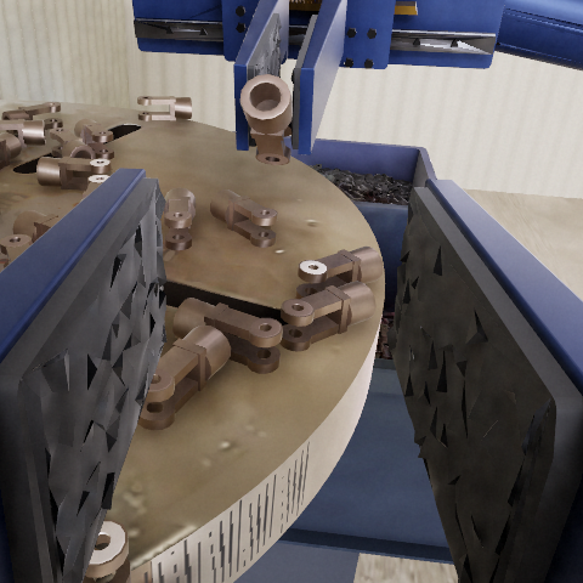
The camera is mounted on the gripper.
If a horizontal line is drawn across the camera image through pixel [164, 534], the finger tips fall above it.
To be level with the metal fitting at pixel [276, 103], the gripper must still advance 0.101 meters.
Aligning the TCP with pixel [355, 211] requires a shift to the right.
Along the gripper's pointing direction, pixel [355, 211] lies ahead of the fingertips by 0.195 meters.
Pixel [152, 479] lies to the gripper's left.
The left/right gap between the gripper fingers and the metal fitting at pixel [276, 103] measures 0.002 meters left.
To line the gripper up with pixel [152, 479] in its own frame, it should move 0.029 meters left and 0.068 meters down.
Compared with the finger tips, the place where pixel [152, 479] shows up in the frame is lower.
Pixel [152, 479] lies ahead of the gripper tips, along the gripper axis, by 0.032 meters.
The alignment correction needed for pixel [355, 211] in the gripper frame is 0.034 meters right and 0.055 meters down.
